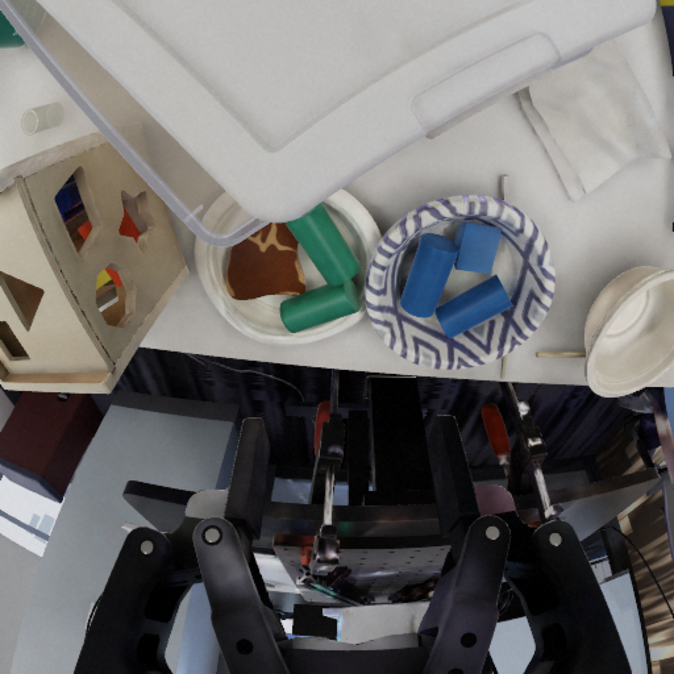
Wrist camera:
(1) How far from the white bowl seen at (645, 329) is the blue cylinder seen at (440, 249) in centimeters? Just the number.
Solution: 28.6
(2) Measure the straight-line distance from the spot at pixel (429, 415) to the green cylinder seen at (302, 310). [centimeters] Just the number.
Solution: 145.1
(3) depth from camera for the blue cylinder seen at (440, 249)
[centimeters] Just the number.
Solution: 22.7
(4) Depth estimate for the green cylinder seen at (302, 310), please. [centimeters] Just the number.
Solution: 27.0
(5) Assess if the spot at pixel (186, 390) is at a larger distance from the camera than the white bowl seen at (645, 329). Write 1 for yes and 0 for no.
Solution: 1
